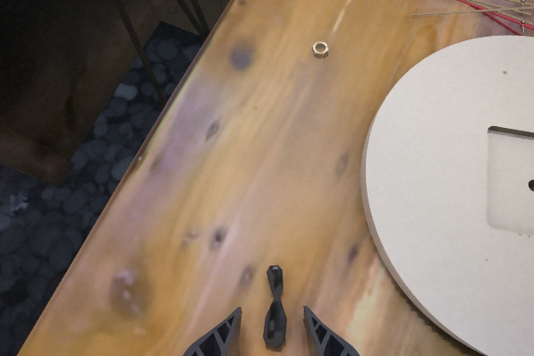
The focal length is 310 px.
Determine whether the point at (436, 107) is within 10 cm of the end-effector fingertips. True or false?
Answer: false
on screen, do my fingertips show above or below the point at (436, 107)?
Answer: In the photo, the fingertips are below the point at (436, 107).
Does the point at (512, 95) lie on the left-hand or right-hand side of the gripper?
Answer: Right for the point at (512, 95).
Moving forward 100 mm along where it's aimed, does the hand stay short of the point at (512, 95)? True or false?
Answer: false
